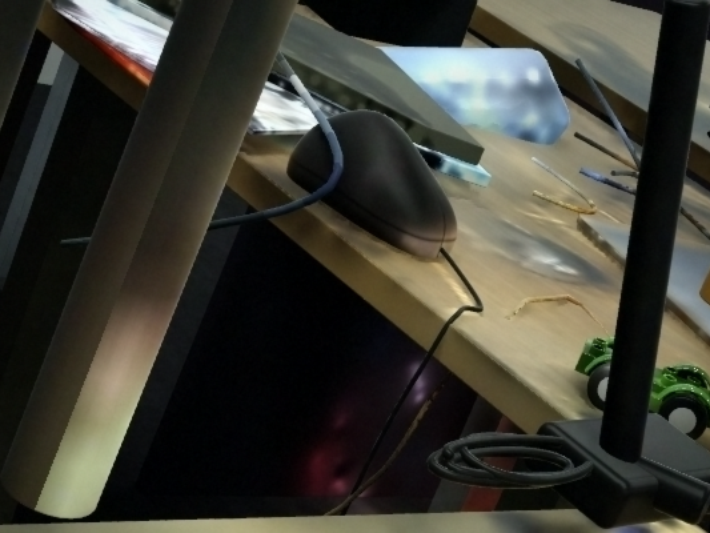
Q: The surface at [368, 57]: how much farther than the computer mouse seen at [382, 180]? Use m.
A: 0.31 metres.
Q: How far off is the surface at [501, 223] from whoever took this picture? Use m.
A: 1.53 metres.
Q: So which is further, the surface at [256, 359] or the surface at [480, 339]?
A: The surface at [256, 359].
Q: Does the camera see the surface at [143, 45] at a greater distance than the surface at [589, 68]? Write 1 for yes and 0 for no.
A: 0
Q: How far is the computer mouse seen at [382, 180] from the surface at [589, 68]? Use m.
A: 0.75 metres.
